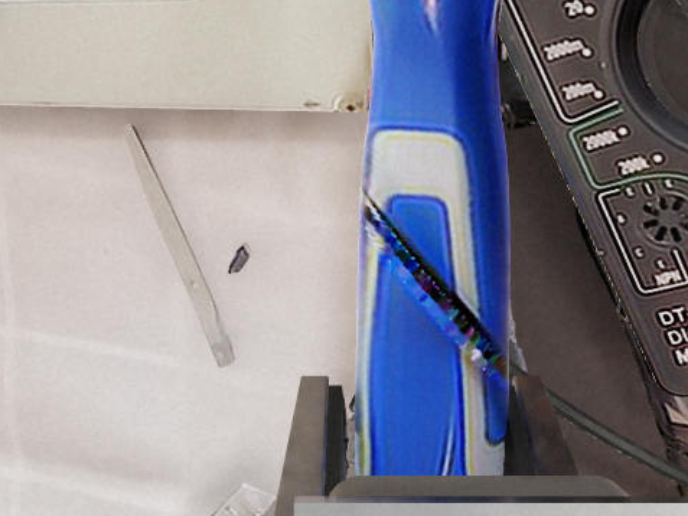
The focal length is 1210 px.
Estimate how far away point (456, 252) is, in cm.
15.2
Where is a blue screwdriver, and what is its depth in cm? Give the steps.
Location: (420, 264)
Endpoints: (372, 80), (498, 81)
Size in the image = √((498 - 372)² + (81 - 80)²) = 126 px
Real size ≈ 1.6 cm
Distance = focal length × real size / size in the image = 1210 × 1.6 / 126 = 15.4 cm
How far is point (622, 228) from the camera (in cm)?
20.2
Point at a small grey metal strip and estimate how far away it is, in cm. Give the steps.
Location: (217, 332)
Endpoints: (126, 125), (230, 366)
Size in the image = √((230 - 126)² + (366 - 125)²) = 262 px
Real size ≈ 5.9 cm
Distance = focal length × real size / size in the image = 1210 × 5.9 / 262 = 27.2 cm
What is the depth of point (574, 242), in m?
0.231
